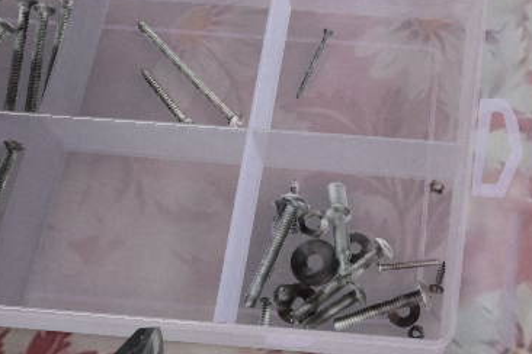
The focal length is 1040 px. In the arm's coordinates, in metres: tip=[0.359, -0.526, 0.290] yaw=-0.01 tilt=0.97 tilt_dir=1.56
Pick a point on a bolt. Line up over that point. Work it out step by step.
Bolt: pixel (47, 9)
Going straight down, the gripper lands: below the image
Offset right in the image ≈ -0.170 m
Offset up in the image ≈ 0.200 m
Image right, in the arm's axes = (cos(yaw), sin(yaw)) = (cos(-0.01), sin(-0.01)) = (1.000, -0.010)
Image up, in the arm's axes = (-sin(yaw), cos(yaw)) = (0.010, 1.000)
Move = offset right · image right + offset up · image up = -0.170 · (1.000, -0.010) + 0.200 · (0.010, 1.000) = (-0.168, 0.202) m
New position = tip + move = (0.359, -0.526) + (-0.168, 0.202) = (0.191, -0.324) m
Distance to move = √((-0.168)² + 0.202²) = 0.263 m
Already lined up (within 0.02 m)? 0.263 ≥ 0.02, so no
